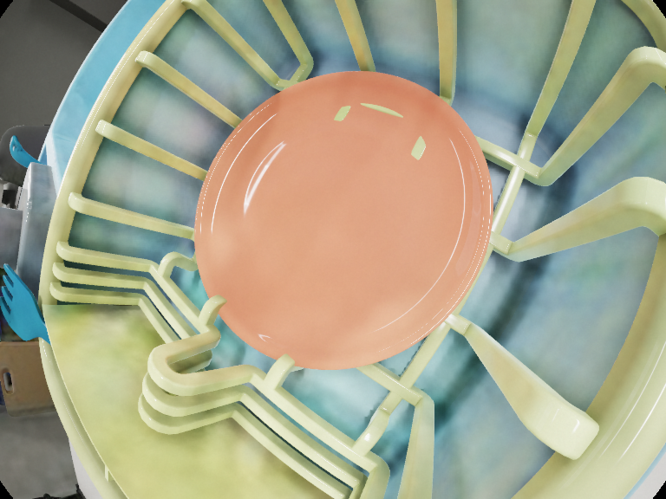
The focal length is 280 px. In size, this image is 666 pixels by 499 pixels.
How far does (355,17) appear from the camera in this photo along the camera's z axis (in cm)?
6.4

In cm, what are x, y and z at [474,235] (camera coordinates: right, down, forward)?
(3.6, -0.4, 6.5)

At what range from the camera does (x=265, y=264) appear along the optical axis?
0.290 feet

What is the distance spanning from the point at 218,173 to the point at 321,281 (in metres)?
0.06

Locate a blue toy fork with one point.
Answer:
(24,319)

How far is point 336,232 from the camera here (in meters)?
0.08

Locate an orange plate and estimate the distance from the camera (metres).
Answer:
(316,270), 0.082 metres

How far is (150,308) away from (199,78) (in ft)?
0.30

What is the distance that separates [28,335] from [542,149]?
0.20 metres

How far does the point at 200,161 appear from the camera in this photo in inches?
4.08

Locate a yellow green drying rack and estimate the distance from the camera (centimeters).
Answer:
(177,443), 5.6 centimeters

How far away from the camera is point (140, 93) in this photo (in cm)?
6.8

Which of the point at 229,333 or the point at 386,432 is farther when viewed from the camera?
the point at 229,333

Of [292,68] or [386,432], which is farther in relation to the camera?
[292,68]

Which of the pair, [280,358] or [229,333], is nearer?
[280,358]

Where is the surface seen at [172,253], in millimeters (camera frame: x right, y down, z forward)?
(-62, 2, 96)

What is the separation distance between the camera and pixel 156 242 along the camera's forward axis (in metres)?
0.10

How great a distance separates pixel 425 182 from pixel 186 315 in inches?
3.45

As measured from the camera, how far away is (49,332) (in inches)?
2.20

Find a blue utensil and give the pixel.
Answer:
(30,159)

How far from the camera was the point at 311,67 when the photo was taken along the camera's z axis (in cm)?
10.2
